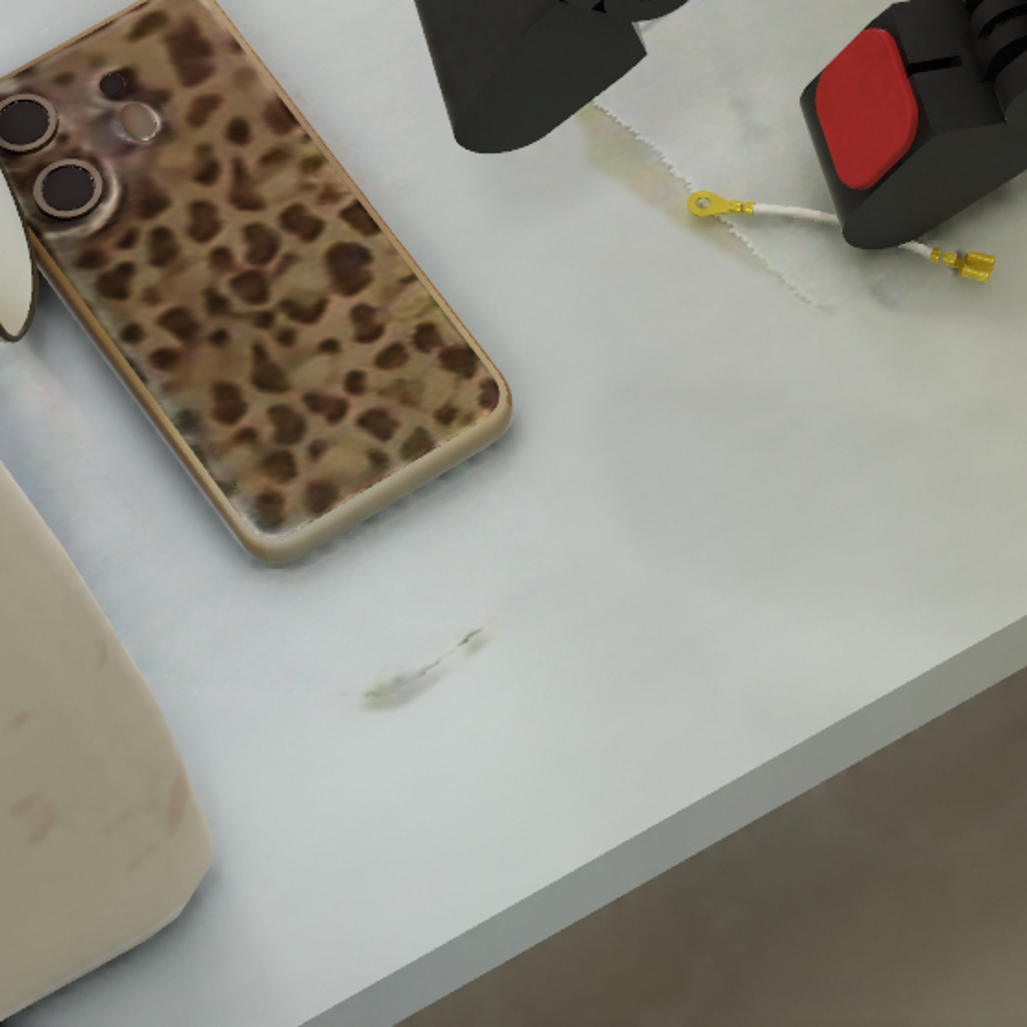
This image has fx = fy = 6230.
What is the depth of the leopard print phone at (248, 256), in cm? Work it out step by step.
Actual size ≈ 7.5 cm
Endpoints: (105, 360), (354, 179)
Apparent size = √((354 − 105)² + (360 − 179)²) = 308 px
Distance = focal length × actual size ÷ apparent size = 6230 × 7.5 ÷ 308 = 151.7 cm
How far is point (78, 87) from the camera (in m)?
1.510
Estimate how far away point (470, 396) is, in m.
1.461
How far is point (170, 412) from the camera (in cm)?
146.0
